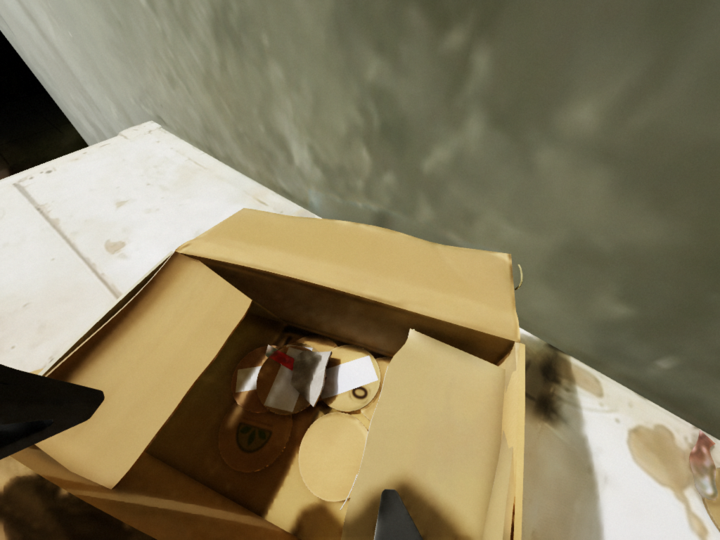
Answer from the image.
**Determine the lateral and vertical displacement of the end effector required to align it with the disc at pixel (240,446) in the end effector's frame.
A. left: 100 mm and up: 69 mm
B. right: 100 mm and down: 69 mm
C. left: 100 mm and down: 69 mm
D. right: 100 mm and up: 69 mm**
C

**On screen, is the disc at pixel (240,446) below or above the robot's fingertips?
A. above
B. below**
A

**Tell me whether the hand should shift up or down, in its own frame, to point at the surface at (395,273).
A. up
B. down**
A

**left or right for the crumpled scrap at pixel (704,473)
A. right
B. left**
A

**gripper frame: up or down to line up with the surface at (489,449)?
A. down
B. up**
A

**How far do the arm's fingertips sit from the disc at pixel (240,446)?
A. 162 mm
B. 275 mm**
A

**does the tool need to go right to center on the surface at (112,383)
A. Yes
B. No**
B

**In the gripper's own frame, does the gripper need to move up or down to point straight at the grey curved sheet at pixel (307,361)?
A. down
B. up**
A

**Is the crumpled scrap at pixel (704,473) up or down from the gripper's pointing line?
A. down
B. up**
A

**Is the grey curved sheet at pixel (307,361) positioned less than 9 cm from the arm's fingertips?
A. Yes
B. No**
B

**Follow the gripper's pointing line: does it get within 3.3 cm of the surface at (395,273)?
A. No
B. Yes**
A

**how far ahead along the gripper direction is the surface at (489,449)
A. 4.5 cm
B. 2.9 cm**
A

